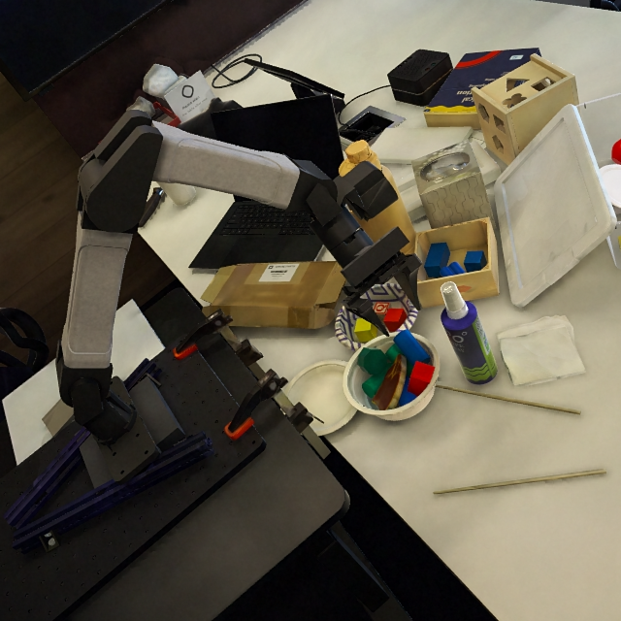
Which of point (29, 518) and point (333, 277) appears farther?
point (333, 277)

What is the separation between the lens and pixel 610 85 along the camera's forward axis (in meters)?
1.286

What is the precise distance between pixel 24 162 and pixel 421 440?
6.683ft

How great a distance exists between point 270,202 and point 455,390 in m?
0.405

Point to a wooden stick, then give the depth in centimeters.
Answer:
(534,479), 80.9 centimeters

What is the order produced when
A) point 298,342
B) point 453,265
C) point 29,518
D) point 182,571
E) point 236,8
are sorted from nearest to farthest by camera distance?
point 182,571 → point 29,518 → point 453,265 → point 298,342 → point 236,8

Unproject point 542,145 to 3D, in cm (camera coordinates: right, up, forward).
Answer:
(41.1, 29.3, 111.4)

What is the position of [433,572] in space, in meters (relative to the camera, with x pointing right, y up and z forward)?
(0.301, -0.643, 1.542)

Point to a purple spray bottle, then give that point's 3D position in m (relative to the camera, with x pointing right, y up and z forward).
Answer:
(478,361), at (0.241, -0.073, 0.901)

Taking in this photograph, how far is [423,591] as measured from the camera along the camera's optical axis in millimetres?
1523

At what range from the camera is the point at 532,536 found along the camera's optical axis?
769 mm

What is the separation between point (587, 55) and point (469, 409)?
930 mm

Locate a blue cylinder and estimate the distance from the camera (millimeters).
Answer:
(418,355), 943 millimeters

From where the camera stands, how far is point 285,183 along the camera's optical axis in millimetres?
783

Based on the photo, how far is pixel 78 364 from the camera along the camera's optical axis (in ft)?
2.626

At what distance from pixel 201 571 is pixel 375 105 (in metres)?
1.258

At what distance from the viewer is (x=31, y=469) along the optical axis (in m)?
0.994

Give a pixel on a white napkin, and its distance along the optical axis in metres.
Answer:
(555, 343), 0.929 metres

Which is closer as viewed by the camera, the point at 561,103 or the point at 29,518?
the point at 29,518

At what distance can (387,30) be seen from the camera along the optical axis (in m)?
1.913

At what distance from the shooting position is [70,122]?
2.188 metres
